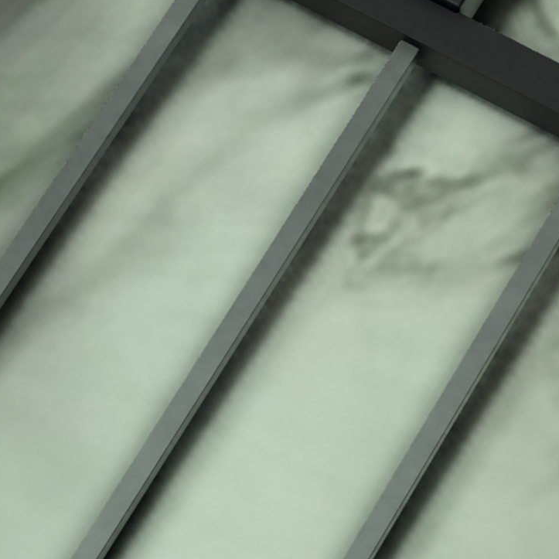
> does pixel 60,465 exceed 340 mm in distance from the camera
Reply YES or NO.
YES
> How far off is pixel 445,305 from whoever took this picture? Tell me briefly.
Approximately 811 mm.
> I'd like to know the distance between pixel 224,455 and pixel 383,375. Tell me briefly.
Estimated: 48 mm.
